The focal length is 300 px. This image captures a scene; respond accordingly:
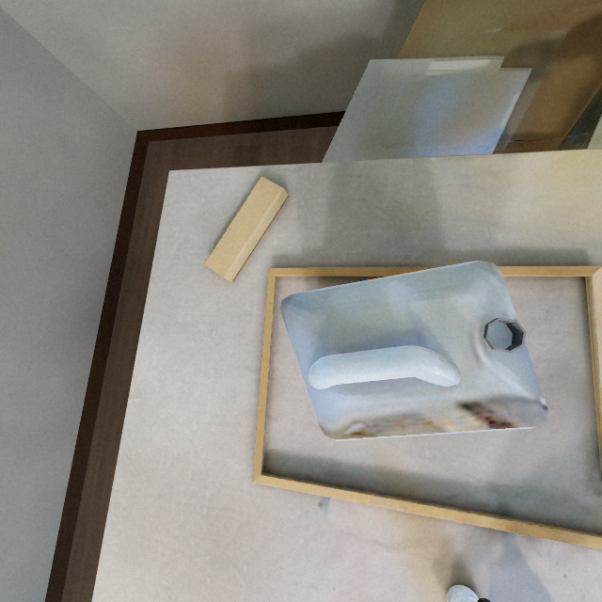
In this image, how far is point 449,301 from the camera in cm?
21.5

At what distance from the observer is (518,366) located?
0.683 feet

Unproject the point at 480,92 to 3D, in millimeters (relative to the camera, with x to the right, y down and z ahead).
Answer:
(492, -573, 811)

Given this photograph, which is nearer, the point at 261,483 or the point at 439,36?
the point at 261,483

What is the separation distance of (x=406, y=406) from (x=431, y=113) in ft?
3.207

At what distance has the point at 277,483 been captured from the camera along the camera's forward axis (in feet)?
1.348

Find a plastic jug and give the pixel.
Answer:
[371,363]

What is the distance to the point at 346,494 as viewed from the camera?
15.24 inches

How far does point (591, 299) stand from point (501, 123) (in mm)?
772

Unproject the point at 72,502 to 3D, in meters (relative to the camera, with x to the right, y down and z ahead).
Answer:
(-1.138, 1.007, 1.472)

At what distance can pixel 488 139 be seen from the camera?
0.929 meters

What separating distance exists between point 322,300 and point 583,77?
3.367 ft

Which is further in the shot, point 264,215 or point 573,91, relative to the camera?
point 573,91

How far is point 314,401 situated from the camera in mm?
246

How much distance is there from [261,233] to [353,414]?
1.149 feet

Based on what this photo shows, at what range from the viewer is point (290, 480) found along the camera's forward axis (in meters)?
0.408

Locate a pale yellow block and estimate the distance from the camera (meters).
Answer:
(250, 216), 0.483 meters

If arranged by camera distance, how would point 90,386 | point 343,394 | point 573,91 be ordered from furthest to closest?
1. point 90,386
2. point 573,91
3. point 343,394

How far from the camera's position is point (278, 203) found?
0.487 metres
